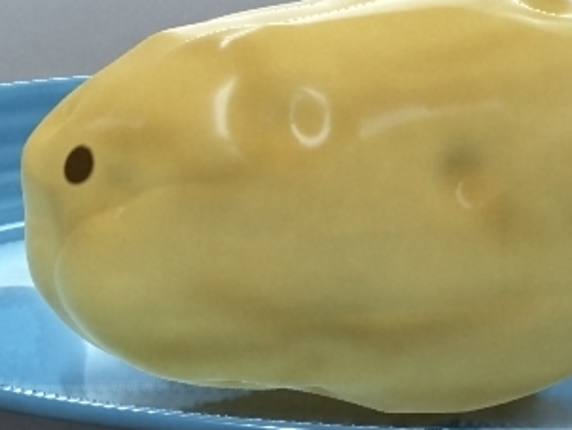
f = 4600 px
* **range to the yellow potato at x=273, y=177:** 559 mm
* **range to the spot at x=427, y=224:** 566 mm
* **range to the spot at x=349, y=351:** 570 mm
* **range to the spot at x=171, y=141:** 561 mm
